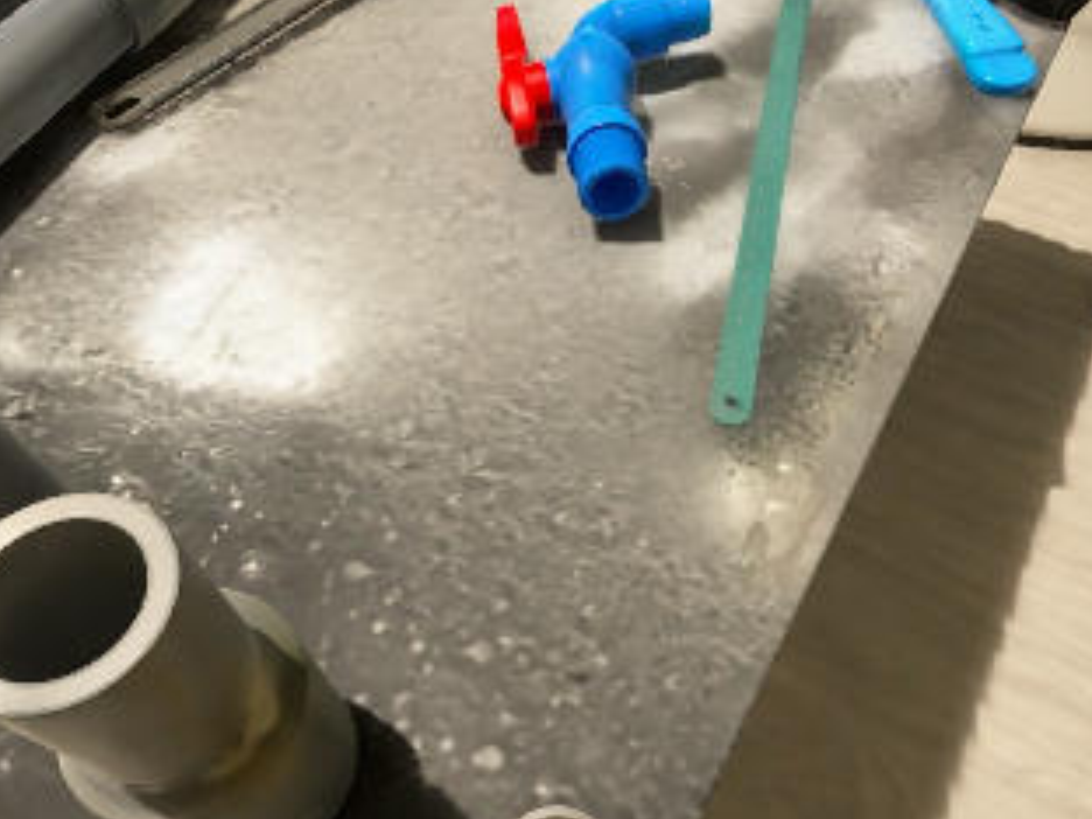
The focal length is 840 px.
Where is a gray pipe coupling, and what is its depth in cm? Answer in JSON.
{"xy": [169, 708], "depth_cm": 11.1}
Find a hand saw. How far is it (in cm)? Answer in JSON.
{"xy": [260, 29], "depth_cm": 30.9}
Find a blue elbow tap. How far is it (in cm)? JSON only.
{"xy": [572, 96], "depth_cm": 26.0}
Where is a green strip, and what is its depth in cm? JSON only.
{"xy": [761, 267], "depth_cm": 24.8}
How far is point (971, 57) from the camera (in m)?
0.29
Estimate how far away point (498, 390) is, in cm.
22.8
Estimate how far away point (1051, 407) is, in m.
0.56
